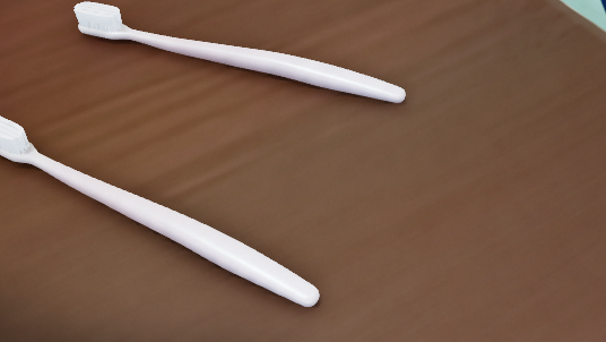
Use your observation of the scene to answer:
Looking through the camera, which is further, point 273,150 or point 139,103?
point 139,103

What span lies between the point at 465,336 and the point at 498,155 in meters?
0.10

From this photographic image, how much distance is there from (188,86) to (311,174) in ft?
0.30

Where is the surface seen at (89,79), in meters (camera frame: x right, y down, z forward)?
(-0.108, -0.047, 0.435)

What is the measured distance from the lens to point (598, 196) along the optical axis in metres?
0.35

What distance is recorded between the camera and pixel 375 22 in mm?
448

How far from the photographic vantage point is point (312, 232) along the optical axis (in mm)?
349

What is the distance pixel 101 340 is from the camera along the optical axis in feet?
1.06

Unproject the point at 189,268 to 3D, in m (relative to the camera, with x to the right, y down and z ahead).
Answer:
(-0.046, 0.040, 0.343)

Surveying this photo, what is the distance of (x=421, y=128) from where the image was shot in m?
0.39

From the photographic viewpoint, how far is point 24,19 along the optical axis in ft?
1.57

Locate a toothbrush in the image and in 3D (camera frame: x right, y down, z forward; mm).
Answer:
[291,67], at (-6, -51, 413)

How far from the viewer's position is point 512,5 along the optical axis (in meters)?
0.45

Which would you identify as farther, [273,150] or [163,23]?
[163,23]

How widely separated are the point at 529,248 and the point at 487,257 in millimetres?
18

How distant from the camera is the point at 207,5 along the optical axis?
0.47 metres

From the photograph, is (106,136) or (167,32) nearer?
(106,136)

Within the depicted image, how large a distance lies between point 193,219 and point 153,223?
0.02m
